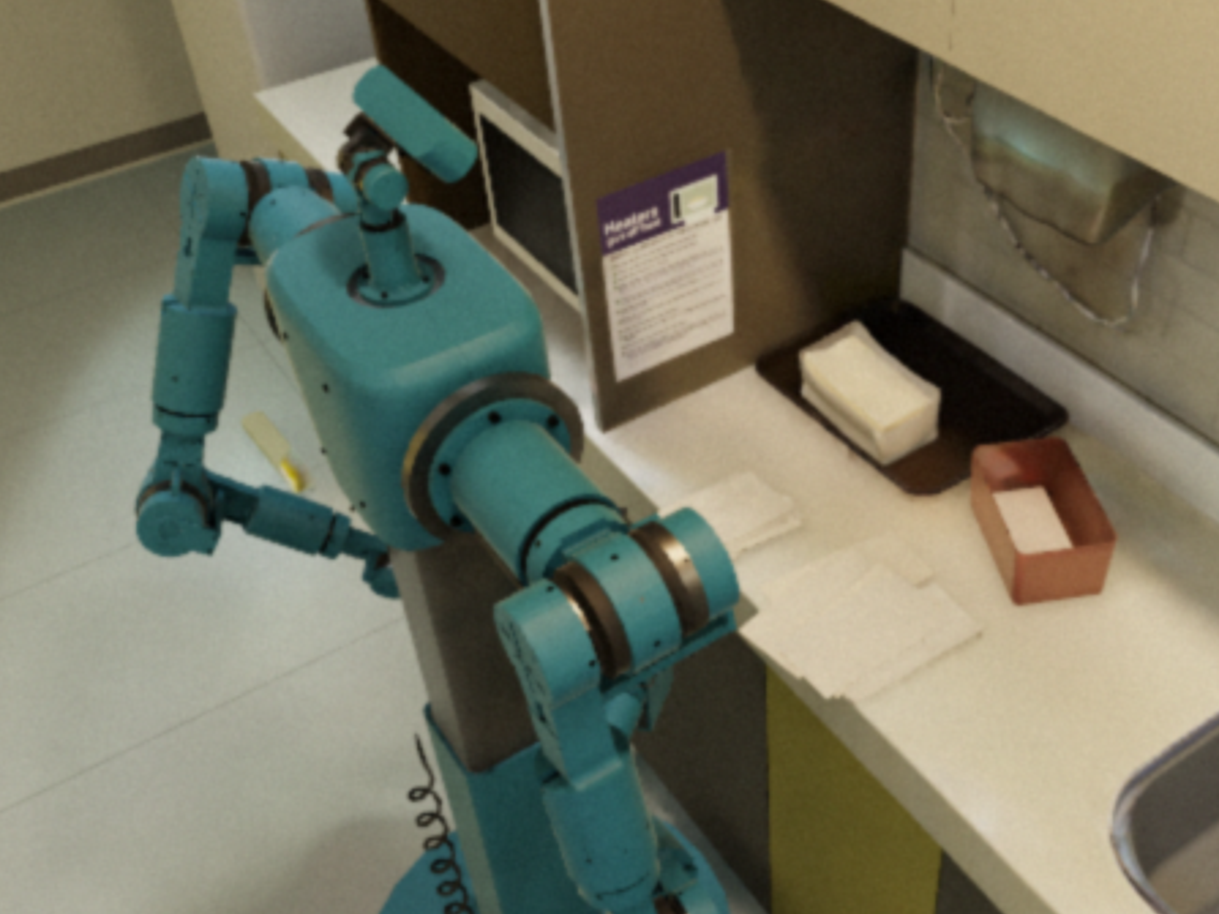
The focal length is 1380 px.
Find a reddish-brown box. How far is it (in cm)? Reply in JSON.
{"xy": [1070, 571], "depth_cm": 172.2}
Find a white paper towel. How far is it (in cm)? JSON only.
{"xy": [740, 519], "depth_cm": 187.8}
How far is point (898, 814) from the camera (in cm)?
171.3
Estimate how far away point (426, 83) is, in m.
2.282
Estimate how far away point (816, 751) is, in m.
1.851
